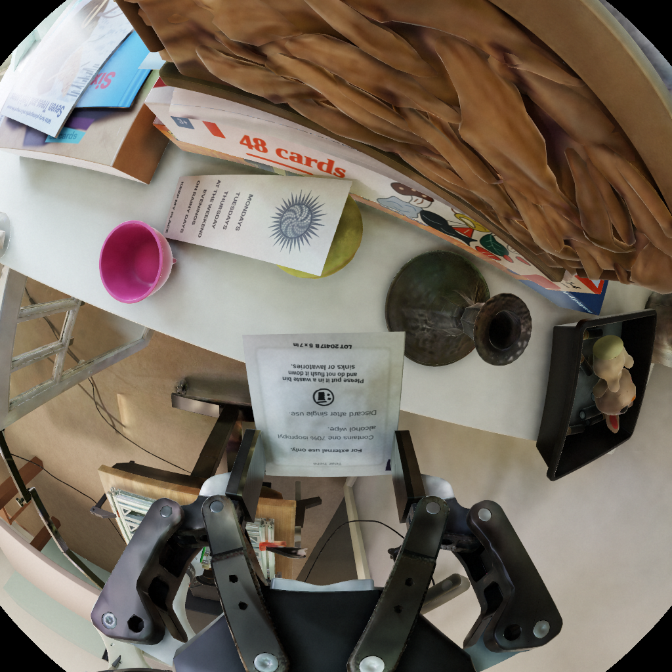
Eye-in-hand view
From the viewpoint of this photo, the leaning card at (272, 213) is 6 inches away.
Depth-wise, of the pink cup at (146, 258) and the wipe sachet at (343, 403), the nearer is the wipe sachet.
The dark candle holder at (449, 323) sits 8 inches from the camera.
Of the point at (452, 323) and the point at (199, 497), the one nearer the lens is the point at (199, 497).
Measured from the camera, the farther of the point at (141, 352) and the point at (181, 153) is the point at (141, 352).
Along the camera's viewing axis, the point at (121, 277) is 7 inches out.
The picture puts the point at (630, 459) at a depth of 11 inches.
